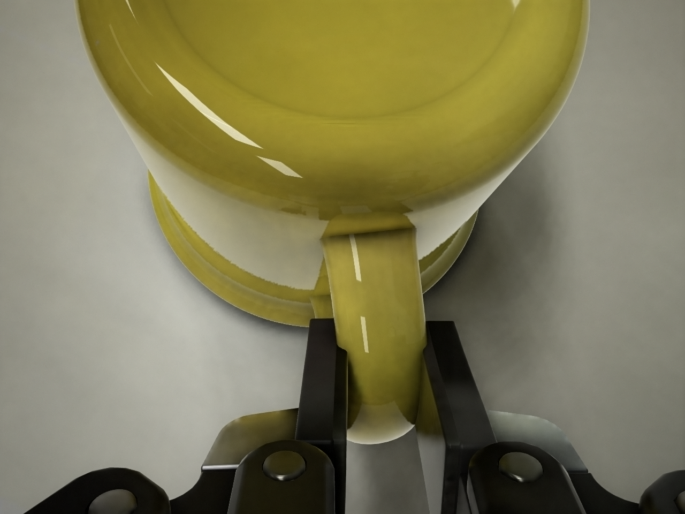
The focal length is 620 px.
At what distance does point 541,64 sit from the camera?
98 mm

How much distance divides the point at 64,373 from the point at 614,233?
164 mm

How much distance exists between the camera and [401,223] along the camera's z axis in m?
0.102

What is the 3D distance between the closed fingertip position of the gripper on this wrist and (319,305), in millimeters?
37

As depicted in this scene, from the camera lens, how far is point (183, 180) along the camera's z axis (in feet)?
0.333

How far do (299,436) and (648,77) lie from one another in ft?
0.560

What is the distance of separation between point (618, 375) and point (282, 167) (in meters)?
0.127

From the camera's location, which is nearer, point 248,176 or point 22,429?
point 248,176

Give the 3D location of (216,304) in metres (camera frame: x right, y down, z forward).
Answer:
(-0.037, 0.014, 0.181)

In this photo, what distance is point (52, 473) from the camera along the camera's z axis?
0.562 ft

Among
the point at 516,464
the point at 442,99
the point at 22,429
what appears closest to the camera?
the point at 516,464

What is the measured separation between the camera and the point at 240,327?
17.9 centimetres

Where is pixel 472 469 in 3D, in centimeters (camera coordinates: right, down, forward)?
(1.6, 2.5, 7.5)

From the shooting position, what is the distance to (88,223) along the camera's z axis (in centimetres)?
18.9

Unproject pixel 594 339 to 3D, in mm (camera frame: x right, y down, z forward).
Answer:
(71, 23, 175)

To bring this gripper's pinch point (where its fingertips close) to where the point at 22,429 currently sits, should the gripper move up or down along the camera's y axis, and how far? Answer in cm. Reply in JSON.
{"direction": "down", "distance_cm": 2.7}

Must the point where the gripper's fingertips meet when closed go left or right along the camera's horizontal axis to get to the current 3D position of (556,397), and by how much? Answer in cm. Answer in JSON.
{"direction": "right", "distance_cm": 5.2}

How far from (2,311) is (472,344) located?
0.137 m

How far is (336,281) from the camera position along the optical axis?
4.10 inches

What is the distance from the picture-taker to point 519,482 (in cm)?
7.2

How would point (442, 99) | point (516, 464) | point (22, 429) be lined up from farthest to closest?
point (22, 429)
point (442, 99)
point (516, 464)

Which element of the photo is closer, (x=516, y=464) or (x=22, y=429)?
(x=516, y=464)

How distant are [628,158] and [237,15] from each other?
5.39 inches

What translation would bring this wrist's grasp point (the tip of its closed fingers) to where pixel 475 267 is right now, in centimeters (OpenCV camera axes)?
(3.2, -1.8, 6.1)

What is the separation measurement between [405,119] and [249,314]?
0.331 ft

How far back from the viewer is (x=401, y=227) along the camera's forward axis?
0.344 feet

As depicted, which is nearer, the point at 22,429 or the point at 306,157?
the point at 306,157
